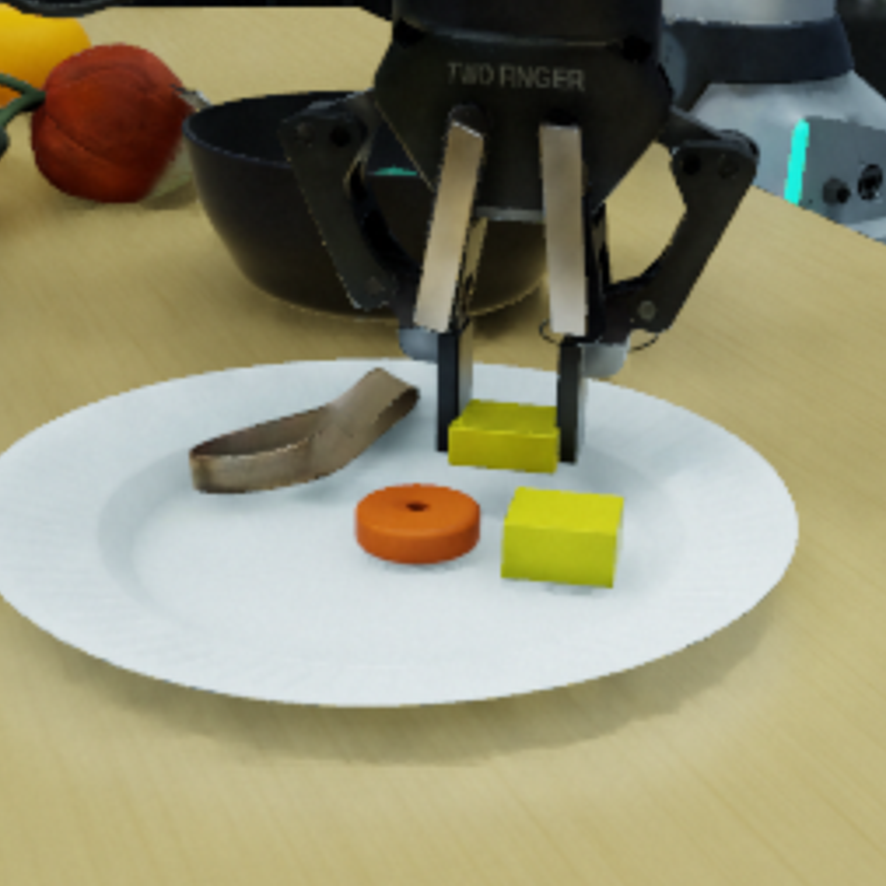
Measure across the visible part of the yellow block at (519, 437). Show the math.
Actual size ~ 3.3 cm
Opposite edges: (448, 430), (559, 441)
Size in the image = sqrt((559 - 448)**2 + (441 - 430)**2) = 112 px
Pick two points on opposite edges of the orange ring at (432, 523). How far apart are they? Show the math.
Actual size ~ 3.5 cm
Opposite edges: (353, 523), (478, 523)
Size in the image = 478 - 353 = 125 px
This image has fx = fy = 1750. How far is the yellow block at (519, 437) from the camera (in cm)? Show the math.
Depth = focal length * actual size / size in the image = 1750 * 3.3 / 112 = 51.6 cm
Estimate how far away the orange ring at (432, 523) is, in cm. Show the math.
Depth = focal length * actual size / size in the image = 1750 * 3.5 / 125 = 49.0 cm
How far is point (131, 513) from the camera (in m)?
0.500
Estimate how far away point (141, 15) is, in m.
1.405
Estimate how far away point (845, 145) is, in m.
1.077
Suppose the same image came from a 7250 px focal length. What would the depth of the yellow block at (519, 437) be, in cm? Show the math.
Depth = focal length * actual size / size in the image = 7250 * 3.3 / 112 = 213.6 cm
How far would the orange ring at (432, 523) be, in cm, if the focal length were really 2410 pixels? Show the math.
Depth = focal length * actual size / size in the image = 2410 * 3.5 / 125 = 67.5 cm
